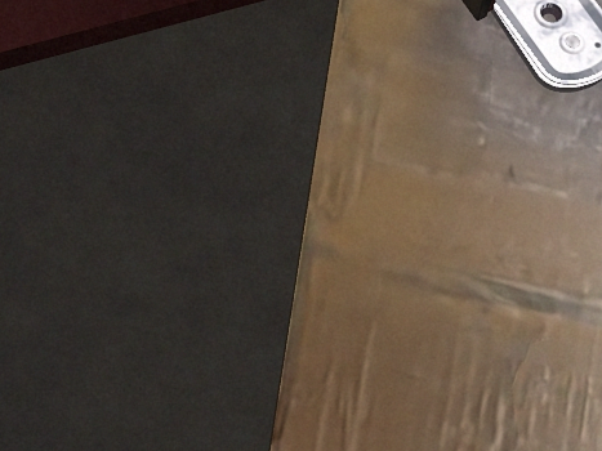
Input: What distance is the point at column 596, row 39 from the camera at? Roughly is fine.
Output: Roughly 203 centimetres.
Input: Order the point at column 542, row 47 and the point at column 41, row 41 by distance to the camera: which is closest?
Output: The point at column 542, row 47, by the look of it.
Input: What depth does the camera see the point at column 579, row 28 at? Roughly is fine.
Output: Estimated at 203 centimetres.
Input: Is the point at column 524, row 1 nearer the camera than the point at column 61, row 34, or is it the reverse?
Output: The point at column 524, row 1, I think.
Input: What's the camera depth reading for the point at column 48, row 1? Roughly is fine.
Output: It's 283 centimetres away.
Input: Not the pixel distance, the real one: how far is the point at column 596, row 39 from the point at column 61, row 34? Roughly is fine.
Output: 83 centimetres or so.
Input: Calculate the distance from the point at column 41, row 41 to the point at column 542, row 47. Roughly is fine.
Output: The distance is about 83 centimetres.
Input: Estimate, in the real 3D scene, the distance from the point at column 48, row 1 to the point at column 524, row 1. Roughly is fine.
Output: Approximately 83 centimetres.
